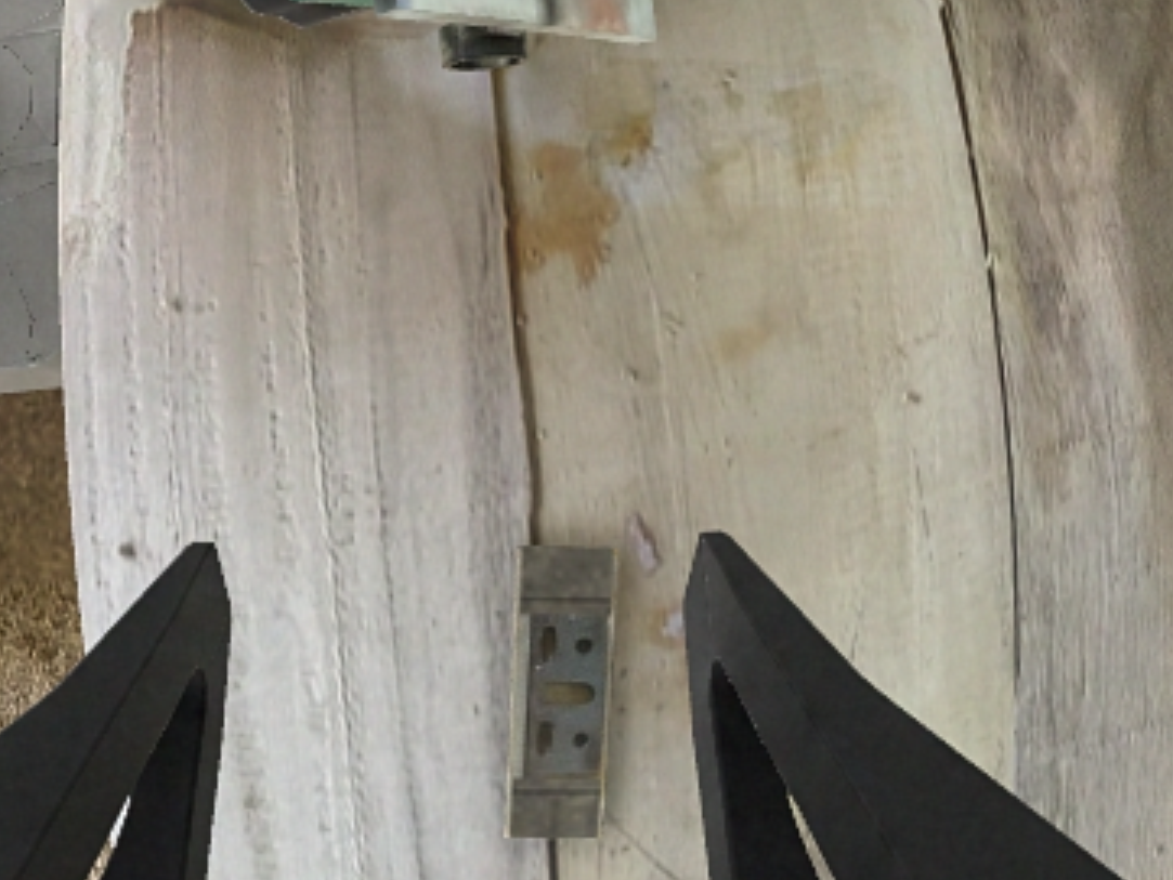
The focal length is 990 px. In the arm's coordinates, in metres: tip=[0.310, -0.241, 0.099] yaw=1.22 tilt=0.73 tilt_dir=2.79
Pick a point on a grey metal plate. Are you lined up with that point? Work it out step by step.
Grey metal plate: pixel (550, 745)
Where the gripper would land if lowered vertically: (455, 506)
Gap right in the image ≈ 0.026 m
Gap up in the image ≈ -0.065 m
Image right, in the arm's axes = (cos(yaw), sin(yaw)) = (cos(1.22), sin(1.22)) = (0.344, 0.939)
Image up, in the arm's axes = (-sin(yaw), cos(yaw)) = (-0.939, 0.344)
Move = gap right × image right + gap up × image up = 0.026 × (0.344, 0.939) + (-0.065) × (-0.939, 0.344) = (0.070, 0.002) m
Target = tip + move = (0.310, -0.241) + (0.070, 0.002) = (0.380, -0.239) m
Distance to move = √(0.070² + 0.002²) = 0.070 m
Lined up (within 0.02 m)? 0.070 ≥ 0.02, so no
